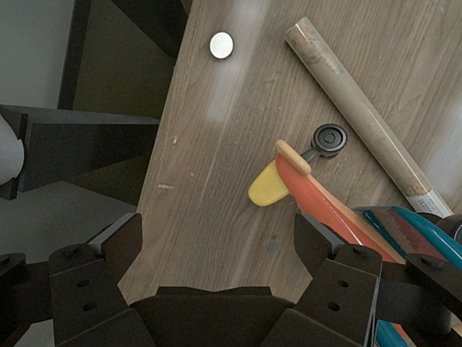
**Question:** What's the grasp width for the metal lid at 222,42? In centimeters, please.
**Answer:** about 3.9 centimetres

